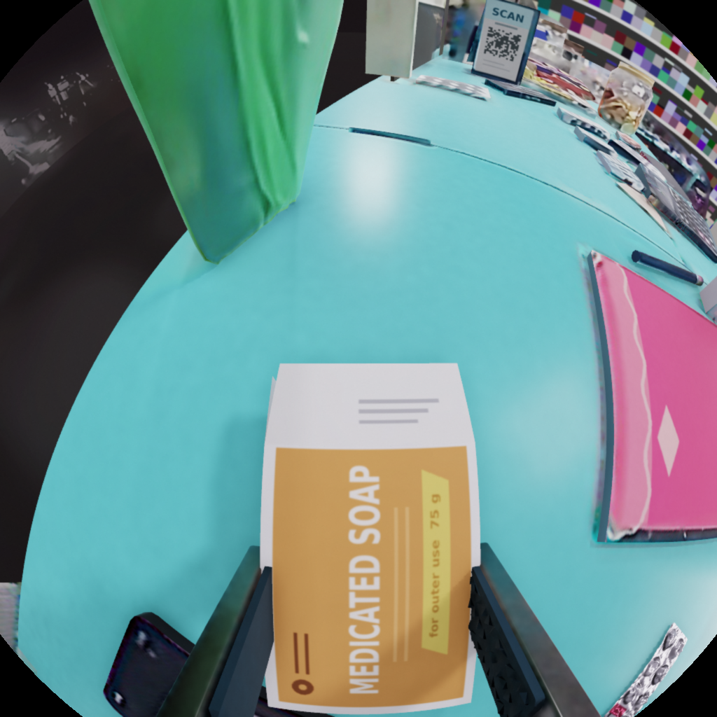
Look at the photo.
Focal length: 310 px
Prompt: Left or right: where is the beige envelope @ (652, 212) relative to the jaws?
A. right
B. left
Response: A.

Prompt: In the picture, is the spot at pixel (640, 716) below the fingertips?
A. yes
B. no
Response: A.

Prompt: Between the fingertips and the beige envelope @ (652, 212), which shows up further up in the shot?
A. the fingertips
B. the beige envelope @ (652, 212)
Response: B.

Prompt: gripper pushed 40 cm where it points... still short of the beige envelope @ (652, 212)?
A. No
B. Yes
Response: A.

